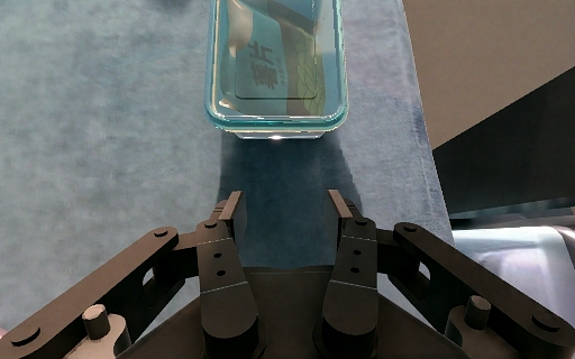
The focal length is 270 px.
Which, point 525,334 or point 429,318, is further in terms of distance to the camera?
point 429,318

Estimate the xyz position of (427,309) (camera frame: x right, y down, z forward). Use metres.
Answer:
(0.049, 0.045, 0.095)

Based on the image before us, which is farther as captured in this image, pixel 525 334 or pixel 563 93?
pixel 563 93

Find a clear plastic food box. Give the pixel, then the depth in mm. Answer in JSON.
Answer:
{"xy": [252, 136], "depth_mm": 245}

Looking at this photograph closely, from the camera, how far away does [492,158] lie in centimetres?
41.8

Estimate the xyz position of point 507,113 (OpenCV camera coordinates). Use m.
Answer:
(0.316, -0.095, 0.390)

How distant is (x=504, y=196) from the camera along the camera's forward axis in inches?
15.60

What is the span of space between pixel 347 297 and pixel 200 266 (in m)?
0.043

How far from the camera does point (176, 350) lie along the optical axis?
0.061m

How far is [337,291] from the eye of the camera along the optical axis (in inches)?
2.59

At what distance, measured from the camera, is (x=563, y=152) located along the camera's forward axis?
1.029 feet

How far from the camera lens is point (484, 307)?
7.0 centimetres

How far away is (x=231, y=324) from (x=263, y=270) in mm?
31

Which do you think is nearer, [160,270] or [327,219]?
[160,270]

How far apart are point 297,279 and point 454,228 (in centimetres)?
68.9

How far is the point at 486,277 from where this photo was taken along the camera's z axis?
8.1 cm

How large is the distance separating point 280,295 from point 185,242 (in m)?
0.052

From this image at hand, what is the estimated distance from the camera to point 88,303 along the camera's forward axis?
73 millimetres

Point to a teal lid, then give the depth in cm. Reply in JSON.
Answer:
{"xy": [283, 70], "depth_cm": 21.3}
